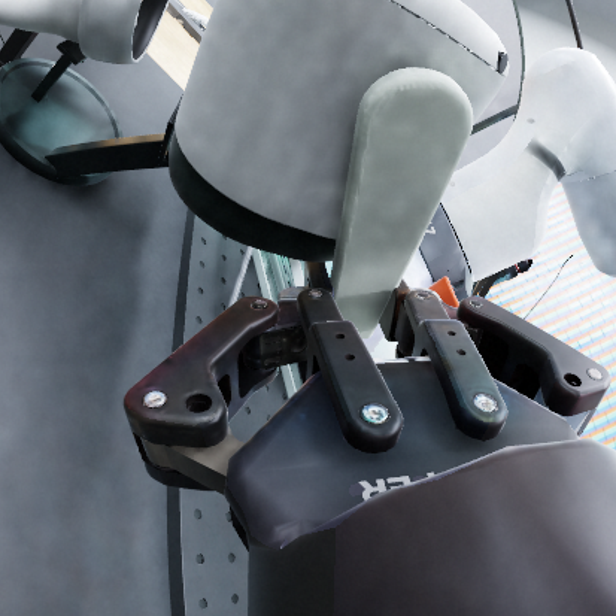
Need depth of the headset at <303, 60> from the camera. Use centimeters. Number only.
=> 7.6
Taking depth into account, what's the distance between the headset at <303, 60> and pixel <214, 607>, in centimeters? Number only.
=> 23.5
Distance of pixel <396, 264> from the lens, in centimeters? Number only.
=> 12.5
